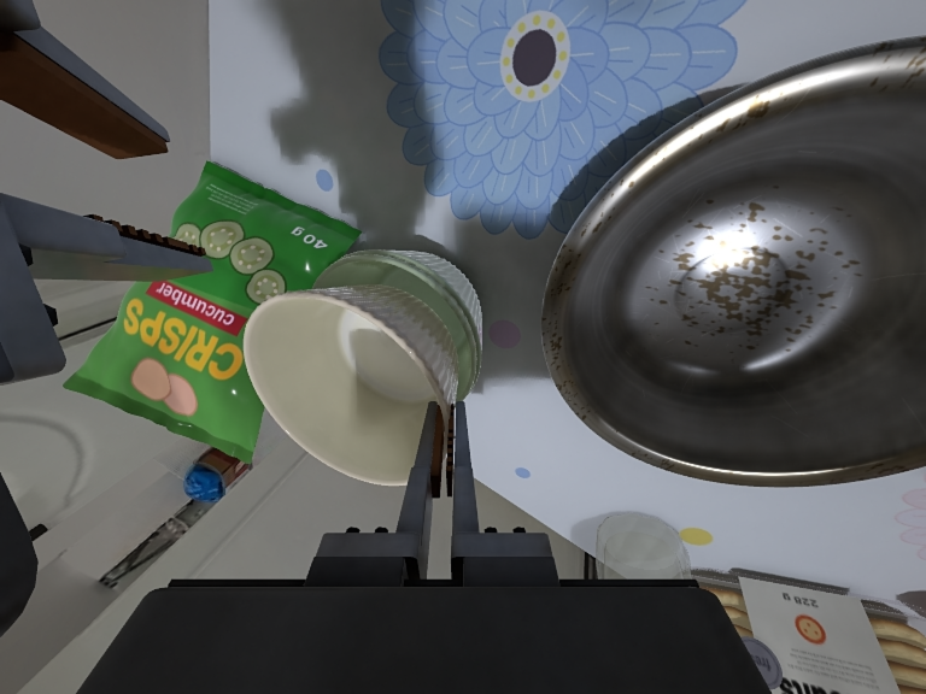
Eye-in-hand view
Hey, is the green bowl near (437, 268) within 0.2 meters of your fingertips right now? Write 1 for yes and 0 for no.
1

